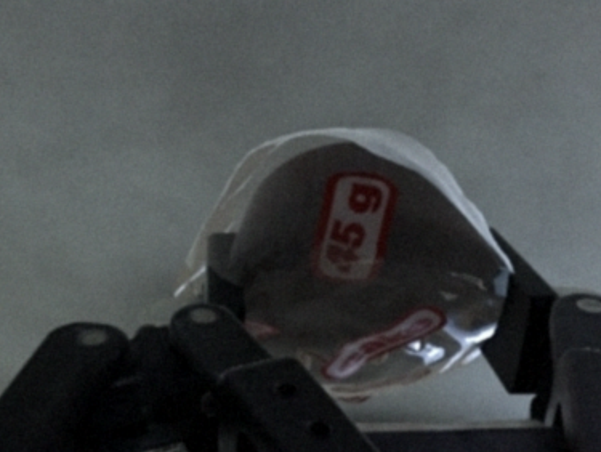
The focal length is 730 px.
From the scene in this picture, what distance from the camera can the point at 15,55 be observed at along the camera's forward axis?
0.567ft

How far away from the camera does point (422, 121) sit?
0.206m

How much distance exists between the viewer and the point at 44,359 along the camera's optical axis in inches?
4.23

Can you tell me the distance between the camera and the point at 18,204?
0.699 feet

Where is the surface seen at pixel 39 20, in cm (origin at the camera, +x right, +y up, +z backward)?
(-6.1, 4.7, -16.6)

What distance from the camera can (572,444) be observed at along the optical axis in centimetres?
9.3

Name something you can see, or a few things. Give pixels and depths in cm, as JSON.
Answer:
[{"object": "brown wrapped snack", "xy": [364, 225], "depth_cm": 13.0}]

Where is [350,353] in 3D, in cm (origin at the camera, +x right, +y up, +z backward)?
(1.0, -2.6, -15.0)

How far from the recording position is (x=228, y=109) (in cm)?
19.4

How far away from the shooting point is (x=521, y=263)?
0.498 feet

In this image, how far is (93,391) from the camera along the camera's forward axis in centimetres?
10.6
